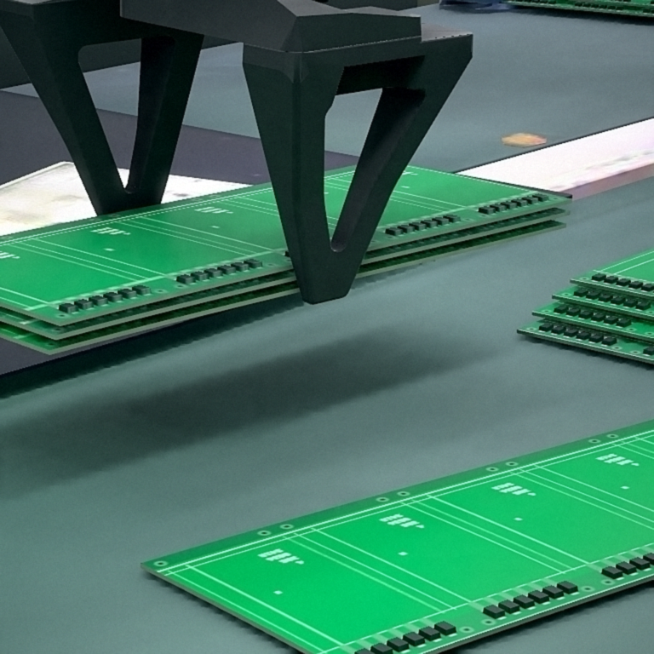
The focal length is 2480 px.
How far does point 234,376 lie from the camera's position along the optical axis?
746 mm

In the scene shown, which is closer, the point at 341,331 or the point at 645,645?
the point at 645,645

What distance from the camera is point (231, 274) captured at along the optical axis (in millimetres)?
651

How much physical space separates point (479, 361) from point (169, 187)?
20.3 centimetres

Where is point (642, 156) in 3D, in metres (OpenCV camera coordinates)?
(0.129, -0.070, 1.018)

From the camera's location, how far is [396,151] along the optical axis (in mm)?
662

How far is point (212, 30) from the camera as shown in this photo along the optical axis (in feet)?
2.08

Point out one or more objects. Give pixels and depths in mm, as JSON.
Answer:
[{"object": "green circuit board", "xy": [542, 563], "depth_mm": 599}]

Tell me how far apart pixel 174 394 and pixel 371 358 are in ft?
0.23

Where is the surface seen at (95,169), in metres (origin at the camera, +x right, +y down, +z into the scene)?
(-0.066, -0.045, 0.713)

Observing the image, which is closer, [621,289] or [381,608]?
[381,608]

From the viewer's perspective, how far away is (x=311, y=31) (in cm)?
61.7

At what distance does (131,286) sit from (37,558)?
0.08m

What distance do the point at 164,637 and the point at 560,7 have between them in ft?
2.73

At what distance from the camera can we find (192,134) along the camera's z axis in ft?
3.40

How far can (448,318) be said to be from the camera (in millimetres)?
810

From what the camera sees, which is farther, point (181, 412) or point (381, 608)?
point (181, 412)

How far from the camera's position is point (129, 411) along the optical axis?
2.338 feet
